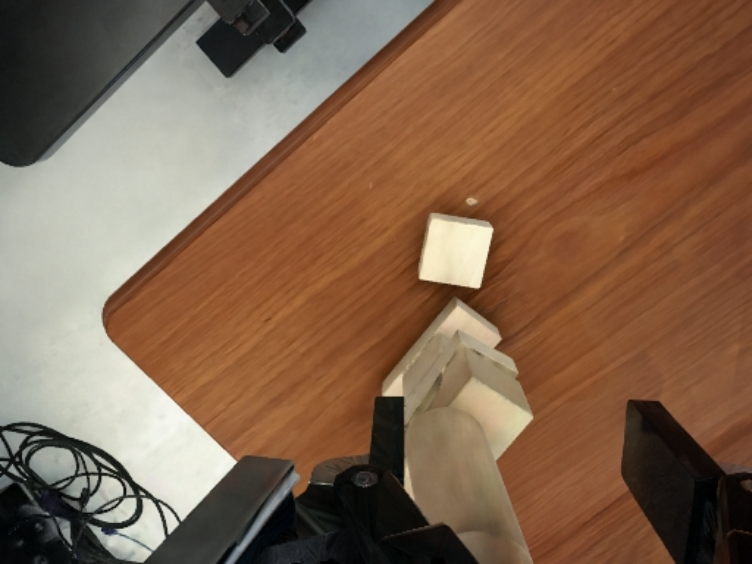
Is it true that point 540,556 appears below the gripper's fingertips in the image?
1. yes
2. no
1.

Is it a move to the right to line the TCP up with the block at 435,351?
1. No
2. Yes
1.

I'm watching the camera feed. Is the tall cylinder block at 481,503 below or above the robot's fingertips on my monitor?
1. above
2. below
2.

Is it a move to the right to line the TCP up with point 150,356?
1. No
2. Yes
1.

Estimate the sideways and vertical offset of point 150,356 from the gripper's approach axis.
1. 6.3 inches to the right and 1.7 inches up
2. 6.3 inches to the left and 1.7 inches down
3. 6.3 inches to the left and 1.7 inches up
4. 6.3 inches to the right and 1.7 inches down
2.

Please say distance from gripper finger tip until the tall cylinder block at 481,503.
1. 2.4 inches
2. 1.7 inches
2.

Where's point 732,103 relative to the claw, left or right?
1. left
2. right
2.

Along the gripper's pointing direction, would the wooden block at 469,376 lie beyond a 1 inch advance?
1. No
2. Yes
2.

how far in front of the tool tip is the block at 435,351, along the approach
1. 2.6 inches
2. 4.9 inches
2.

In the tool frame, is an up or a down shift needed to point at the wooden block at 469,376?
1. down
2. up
1.

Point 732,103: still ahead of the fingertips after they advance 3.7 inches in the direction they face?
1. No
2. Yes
2.

